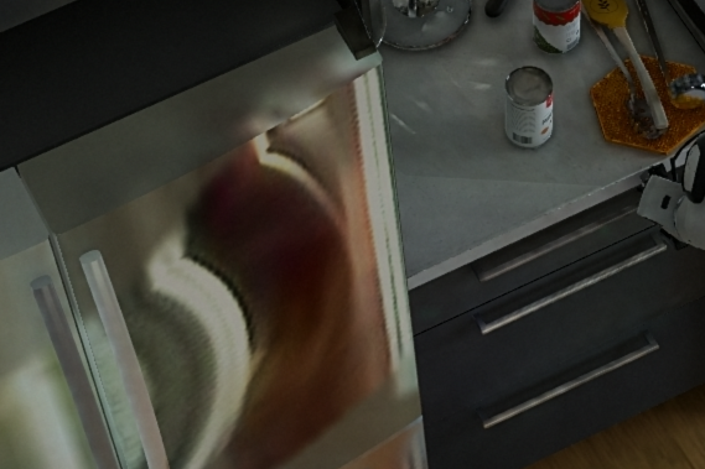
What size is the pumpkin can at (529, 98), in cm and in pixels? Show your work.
Physical size ≈ 13.3 cm
Edges: (529, 65), (529, 148)
Size in pixels = 148 - 65 = 83 px
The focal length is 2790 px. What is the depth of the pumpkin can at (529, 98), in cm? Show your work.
Depth = focal length * physical size / size in pixels = 2790 * 13.3 / 83 = 447.1 cm
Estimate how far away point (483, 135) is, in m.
4.334
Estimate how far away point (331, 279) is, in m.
3.684
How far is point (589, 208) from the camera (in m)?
4.342
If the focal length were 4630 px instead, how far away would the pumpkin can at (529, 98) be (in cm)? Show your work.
Depth = focal length * physical size / size in pixels = 4630 * 13.3 / 83 = 741.9 cm
